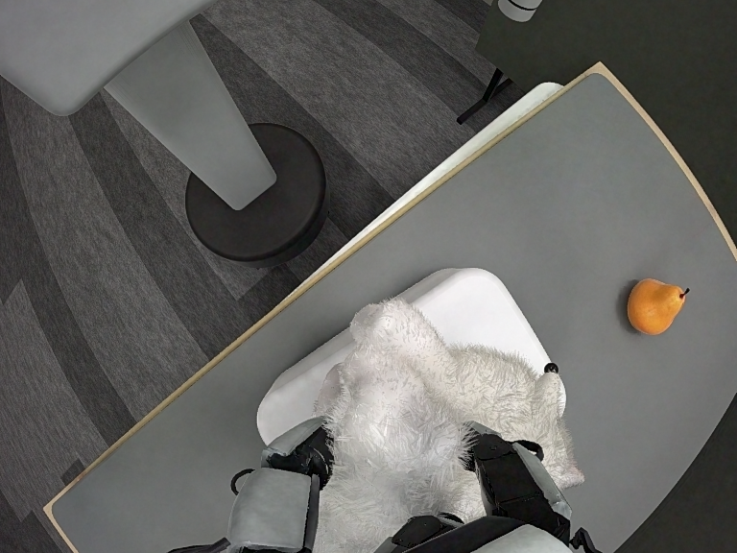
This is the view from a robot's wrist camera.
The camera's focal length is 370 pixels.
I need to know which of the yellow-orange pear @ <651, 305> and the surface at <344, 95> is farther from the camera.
the surface at <344, 95>

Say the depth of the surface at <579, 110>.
about 17.7 inches

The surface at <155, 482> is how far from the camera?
about 14.9 inches

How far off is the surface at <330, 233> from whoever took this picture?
about 48.2 inches

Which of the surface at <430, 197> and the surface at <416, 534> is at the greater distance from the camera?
the surface at <430, 197>

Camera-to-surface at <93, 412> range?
about 44.5 inches

